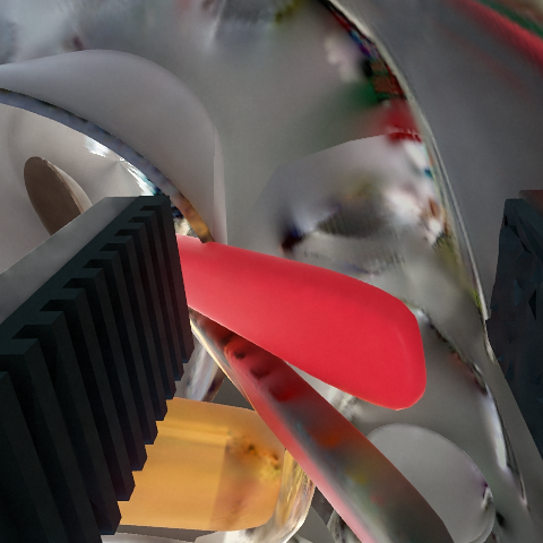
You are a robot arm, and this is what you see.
fingertip plane to the spot at (49, 135) (cm): 12
tool tip to the spot at (87, 153) along axis (cm): 12
forward TCP travel left to the spot at (40, 123) (cm): 12
